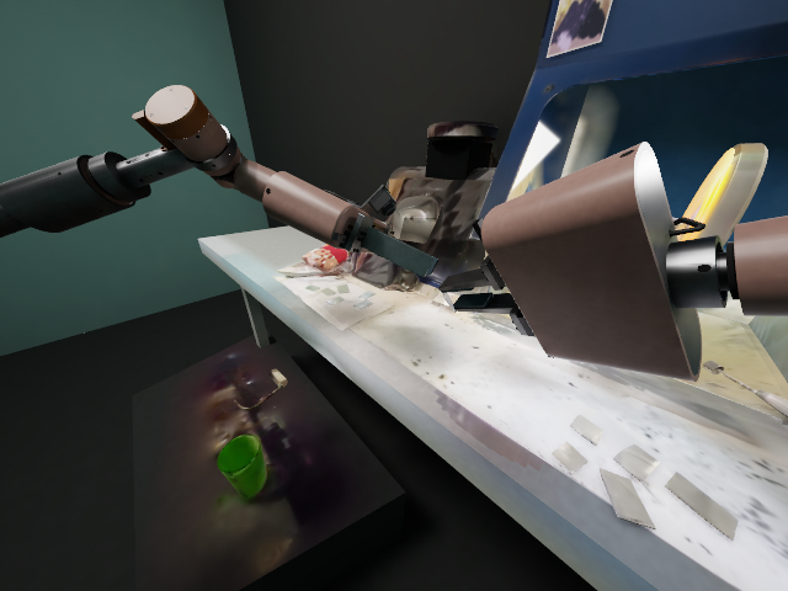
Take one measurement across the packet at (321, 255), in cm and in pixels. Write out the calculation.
Real size ~ 8.9 cm
Endpoints: (308, 252), (344, 263)
Apparent size = sqrt((344 - 308)**2 + (263 - 252)**2) = 38 px
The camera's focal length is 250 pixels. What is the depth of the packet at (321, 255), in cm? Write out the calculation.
Depth = focal length * real size / apparent size = 250 * 8.9 / 38 = 58.6 cm
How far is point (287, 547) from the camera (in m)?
0.527
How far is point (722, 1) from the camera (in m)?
0.215
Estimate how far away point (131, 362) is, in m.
1.325
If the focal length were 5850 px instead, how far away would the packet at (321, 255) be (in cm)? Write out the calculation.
Depth = focal length * real size / apparent size = 5850 * 8.9 / 38 = 1370.1 cm
